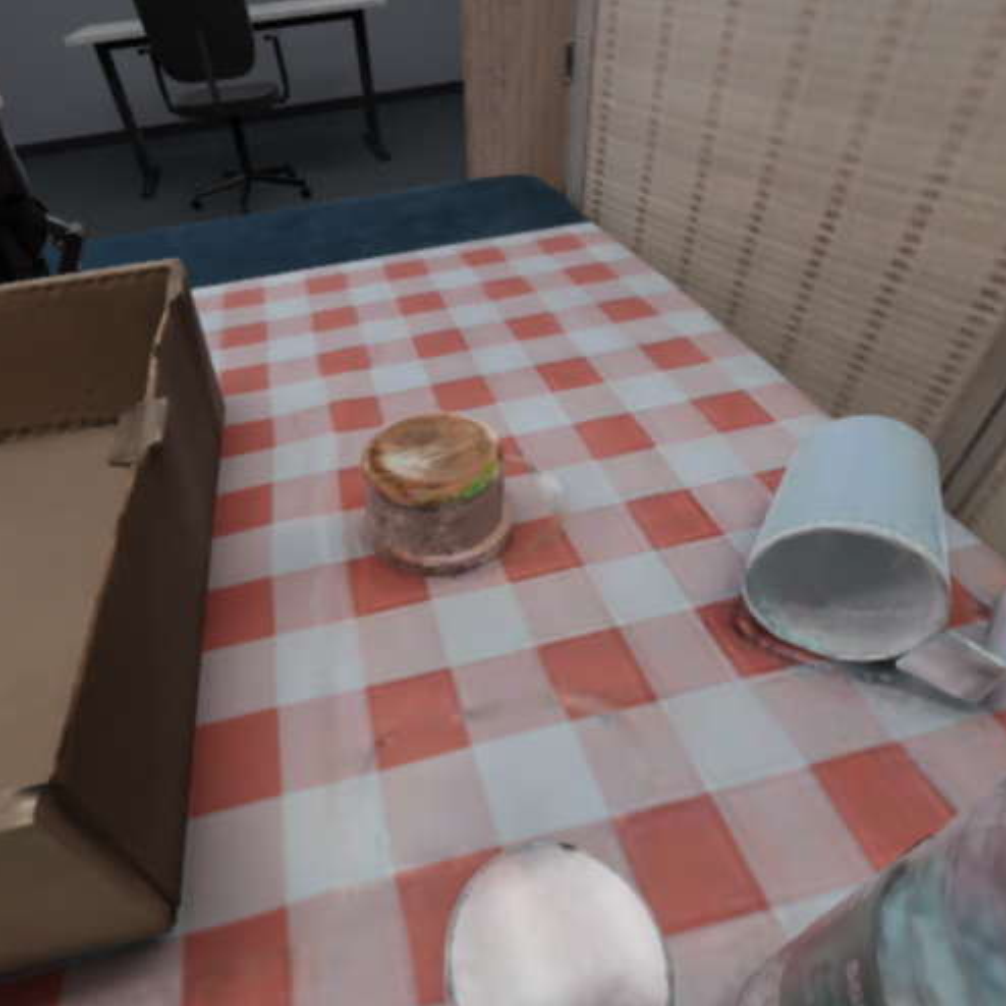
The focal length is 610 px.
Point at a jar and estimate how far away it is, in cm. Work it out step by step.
Position in the image: (461, 550)
Edge pixels: (368, 539), (512, 517)
Apparent size = √((512 - 368)² + (539 - 517)²) = 146 px
Actual size ≈ 8.0 cm
Depth = focal length × actual size / apparent size = 610 × 8.0 / 146 = 33.4 cm
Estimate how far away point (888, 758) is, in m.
0.240
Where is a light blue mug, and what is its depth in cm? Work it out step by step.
Position in the image: (858, 481)
Edge pixels: (862, 661), (938, 470)
Apparent size = √((938 - 862)² + (661 - 470)²) = 206 px
Actual size ≈ 9.3 cm
Depth = focal length × actual size / apparent size = 610 × 9.3 / 206 = 27.5 cm
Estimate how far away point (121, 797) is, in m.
0.184
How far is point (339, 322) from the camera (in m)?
0.548
